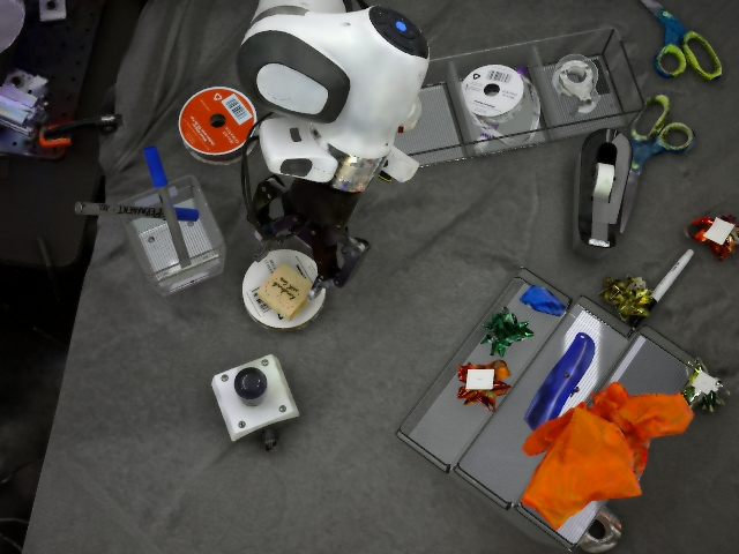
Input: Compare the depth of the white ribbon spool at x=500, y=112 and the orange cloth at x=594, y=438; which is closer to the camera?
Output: Should be the orange cloth.
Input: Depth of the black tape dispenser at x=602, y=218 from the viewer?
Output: The black tape dispenser at x=602, y=218 sits about 1.25 metres away.
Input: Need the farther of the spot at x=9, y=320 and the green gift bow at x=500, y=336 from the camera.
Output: That would be the spot at x=9, y=320.
